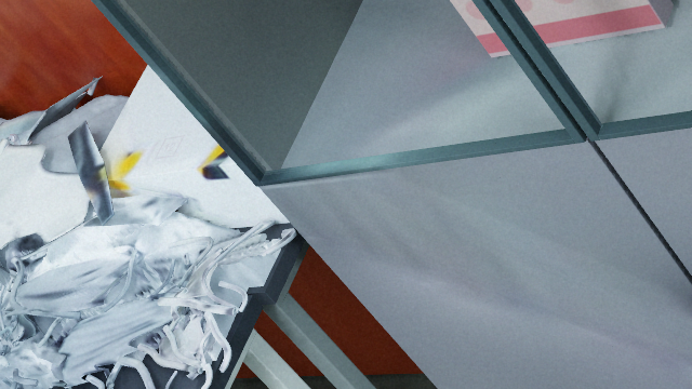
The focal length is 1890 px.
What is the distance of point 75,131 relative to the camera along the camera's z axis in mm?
2601

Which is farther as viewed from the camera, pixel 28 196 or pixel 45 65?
pixel 45 65

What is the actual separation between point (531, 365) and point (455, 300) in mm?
143

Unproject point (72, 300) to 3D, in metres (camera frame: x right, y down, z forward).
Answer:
(-0.355, 0.139, 2.461)

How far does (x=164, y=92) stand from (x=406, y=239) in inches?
18.95

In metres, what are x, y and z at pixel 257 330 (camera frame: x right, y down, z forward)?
(-0.156, 0.240, 3.346)

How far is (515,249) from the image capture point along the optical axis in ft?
7.231

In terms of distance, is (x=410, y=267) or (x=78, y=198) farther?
(x=78, y=198)

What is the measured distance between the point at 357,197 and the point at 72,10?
0.726 metres

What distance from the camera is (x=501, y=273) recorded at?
2.256 m

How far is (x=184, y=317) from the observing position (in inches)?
93.03

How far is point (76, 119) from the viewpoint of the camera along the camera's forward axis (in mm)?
2780

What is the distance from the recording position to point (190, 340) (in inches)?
92.14

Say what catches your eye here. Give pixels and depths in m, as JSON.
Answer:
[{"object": "crumpled grey sheet", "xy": [114, 337], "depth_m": 2.425}, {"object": "dark grey strip", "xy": [100, 189], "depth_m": 2.489}, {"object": "rolled strip", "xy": [146, 347], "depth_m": 2.398}]

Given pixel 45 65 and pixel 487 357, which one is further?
pixel 45 65

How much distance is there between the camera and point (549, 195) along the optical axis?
82.51 inches

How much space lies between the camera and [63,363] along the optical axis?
248.3 centimetres

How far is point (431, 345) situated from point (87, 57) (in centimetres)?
76.2
